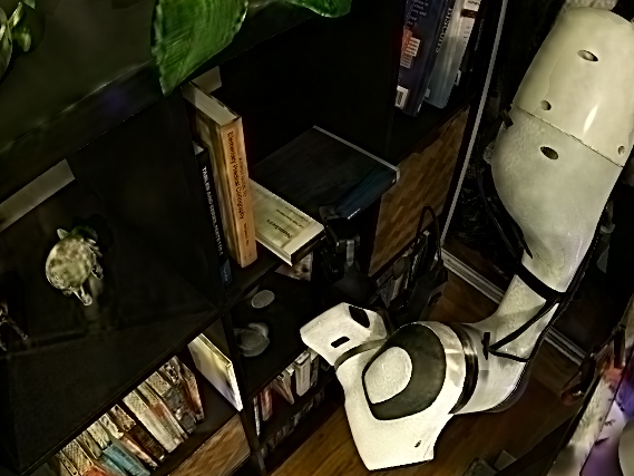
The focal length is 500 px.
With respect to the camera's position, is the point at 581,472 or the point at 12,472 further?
the point at 581,472

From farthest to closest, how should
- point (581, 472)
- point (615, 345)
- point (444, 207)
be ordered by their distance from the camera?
point (444, 207)
point (615, 345)
point (581, 472)

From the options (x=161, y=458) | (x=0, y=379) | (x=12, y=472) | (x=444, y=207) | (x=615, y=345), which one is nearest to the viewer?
(x=12, y=472)

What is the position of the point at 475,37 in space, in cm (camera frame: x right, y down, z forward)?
(31.1, -38.0, 87.9)

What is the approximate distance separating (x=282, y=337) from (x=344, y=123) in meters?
0.455

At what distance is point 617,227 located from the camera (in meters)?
1.762

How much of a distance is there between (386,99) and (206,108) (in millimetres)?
291

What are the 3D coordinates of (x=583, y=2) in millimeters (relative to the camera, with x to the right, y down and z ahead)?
(711, -607, 1091)

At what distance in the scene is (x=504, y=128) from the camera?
393 millimetres

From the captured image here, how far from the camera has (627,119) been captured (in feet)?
1.076

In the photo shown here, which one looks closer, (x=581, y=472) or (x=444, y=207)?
(x=581, y=472)

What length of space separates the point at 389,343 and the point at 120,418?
1.474 feet

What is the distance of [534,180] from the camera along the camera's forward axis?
36.1 cm

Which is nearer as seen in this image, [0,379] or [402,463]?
[402,463]

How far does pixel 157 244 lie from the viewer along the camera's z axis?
0.660 metres

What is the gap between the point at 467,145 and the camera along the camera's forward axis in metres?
1.120

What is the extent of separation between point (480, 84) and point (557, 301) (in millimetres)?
653

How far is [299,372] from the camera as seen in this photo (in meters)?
1.159

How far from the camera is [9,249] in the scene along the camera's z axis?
2.276ft

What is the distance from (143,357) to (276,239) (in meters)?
0.235

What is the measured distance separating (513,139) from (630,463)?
53.3cm

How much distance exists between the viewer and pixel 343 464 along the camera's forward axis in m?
1.532

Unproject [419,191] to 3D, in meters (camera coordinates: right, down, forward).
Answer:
(0.213, -0.097, 1.024)
